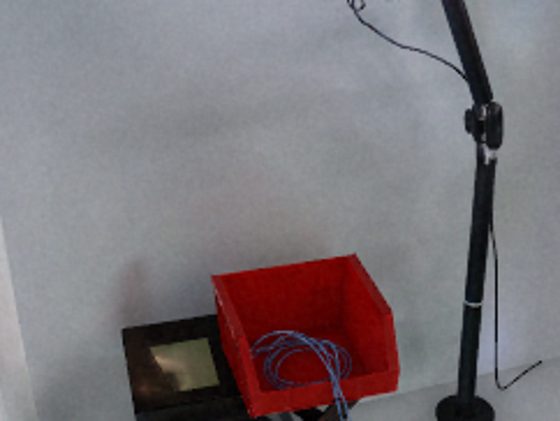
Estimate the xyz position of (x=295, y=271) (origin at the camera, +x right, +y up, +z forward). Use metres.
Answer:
(0.023, -0.094, 1.715)

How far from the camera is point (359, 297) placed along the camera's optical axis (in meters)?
1.677

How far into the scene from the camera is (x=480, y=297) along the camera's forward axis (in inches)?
75.53

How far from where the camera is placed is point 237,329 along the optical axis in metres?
1.561

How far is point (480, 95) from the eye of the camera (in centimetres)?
173.4

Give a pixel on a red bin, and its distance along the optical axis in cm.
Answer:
(332, 285), 174.0 cm

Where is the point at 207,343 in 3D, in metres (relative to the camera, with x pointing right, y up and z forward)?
(-0.114, -0.209, 1.762)

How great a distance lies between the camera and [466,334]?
1.957 m

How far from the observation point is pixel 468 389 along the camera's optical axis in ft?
6.597

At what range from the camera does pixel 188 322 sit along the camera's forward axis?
5.954 feet

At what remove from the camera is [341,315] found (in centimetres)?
177.1
